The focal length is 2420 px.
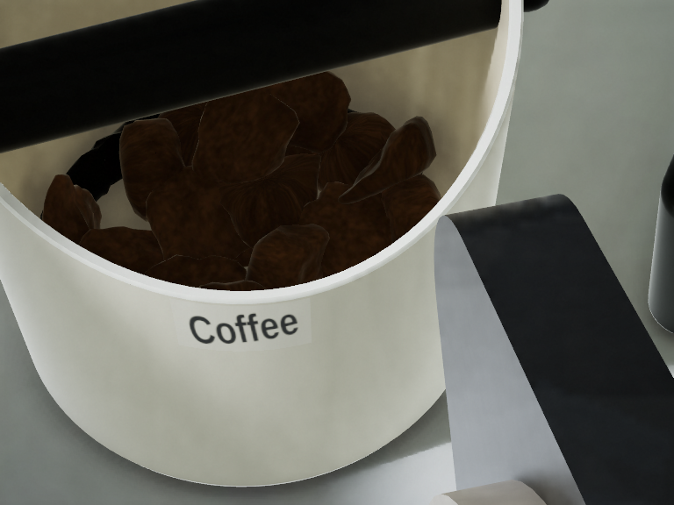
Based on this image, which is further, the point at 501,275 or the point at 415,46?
the point at 415,46

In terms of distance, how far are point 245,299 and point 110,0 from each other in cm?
14.0

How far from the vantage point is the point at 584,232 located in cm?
29.1

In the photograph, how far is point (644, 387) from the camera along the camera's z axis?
261 millimetres

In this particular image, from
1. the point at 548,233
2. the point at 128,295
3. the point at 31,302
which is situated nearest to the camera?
the point at 548,233

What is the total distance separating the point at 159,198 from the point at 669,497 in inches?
17.90

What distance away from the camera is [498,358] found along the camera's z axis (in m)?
0.282

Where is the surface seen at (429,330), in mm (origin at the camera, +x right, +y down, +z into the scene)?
(24, 20, 630)

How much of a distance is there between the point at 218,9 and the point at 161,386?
0.097 m

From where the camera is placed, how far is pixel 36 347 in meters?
0.648

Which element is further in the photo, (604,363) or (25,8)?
(25,8)

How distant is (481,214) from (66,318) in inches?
12.58

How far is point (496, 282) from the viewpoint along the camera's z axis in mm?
283

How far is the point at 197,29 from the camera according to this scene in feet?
1.971

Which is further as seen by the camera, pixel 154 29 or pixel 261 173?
pixel 261 173

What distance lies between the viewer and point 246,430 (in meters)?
0.630

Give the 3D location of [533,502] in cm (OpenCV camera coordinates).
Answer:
(2.2, 2.8, 27.0)

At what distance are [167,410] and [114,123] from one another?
7.7 centimetres

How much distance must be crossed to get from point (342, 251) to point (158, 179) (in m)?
0.058

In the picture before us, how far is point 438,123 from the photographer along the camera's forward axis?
0.690m

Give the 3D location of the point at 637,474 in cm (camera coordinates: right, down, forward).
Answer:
(3.1, 2.3, 24.8)

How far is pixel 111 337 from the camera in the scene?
1.973 ft

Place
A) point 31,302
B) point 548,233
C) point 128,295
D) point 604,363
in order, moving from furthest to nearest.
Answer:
point 31,302, point 128,295, point 548,233, point 604,363
